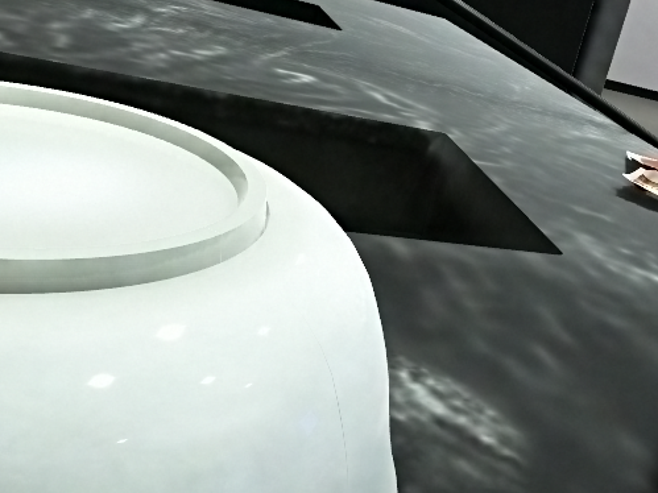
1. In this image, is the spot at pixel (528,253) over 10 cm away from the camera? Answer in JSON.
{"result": true}
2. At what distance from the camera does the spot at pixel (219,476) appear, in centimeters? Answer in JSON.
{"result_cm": 8.1}
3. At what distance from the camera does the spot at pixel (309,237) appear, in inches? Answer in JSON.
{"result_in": 4.3}
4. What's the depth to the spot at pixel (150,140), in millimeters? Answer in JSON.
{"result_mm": 130}
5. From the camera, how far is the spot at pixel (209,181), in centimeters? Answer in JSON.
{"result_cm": 11.9}
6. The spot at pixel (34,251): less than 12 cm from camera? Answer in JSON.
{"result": true}
